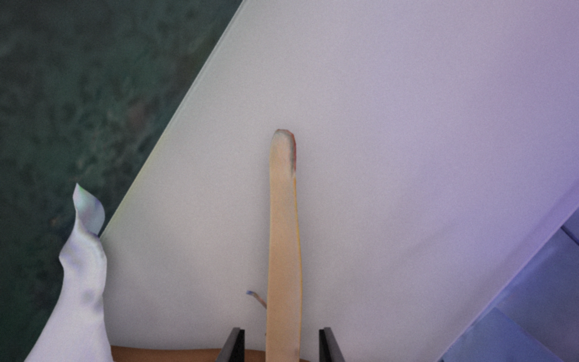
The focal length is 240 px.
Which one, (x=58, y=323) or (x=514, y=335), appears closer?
(x=58, y=323)

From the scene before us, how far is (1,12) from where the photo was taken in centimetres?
17.7

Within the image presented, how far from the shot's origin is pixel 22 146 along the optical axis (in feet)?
0.632

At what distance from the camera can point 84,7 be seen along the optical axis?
177 mm

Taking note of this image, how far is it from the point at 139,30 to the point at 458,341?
45.5 cm

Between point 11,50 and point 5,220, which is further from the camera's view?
point 5,220

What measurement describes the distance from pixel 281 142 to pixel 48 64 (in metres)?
0.204

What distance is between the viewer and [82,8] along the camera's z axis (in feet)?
0.580

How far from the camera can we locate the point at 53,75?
0.604 feet

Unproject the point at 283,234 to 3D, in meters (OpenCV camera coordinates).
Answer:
(-0.003, 0.029, 0.129)

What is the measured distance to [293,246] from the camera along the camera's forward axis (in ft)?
0.426

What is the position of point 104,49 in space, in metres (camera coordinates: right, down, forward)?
(-0.141, -0.100, 0.181)

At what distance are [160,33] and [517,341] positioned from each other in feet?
1.431

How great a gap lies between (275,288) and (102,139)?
7.13 inches

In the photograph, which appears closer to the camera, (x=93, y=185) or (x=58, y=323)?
(x=58, y=323)

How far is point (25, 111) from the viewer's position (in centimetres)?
18.8

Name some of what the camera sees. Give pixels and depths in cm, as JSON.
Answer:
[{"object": "wooden stick", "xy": [280, 233], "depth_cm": 12.9}, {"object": "white cloth", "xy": [78, 332], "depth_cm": 13.9}]

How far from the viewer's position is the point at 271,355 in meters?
0.141
